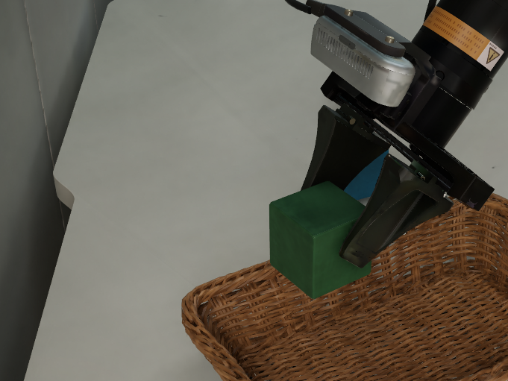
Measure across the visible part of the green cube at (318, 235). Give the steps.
Actual span ~ 6.9 cm
Endpoints: (301, 190), (338, 288)
Apparent span = sqrt((338 - 301)**2 + (288 - 190)**2) = 105 px
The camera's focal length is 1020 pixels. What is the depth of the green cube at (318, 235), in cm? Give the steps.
Depth = focal length * actual span / apparent span = 1020 * 6.9 / 105 = 67.0 cm
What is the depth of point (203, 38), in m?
1.301
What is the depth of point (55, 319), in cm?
82.8
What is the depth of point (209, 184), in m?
1.003
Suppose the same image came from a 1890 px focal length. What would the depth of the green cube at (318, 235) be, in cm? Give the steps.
Depth = focal length * actual span / apparent span = 1890 * 6.9 / 105 = 124.2 cm
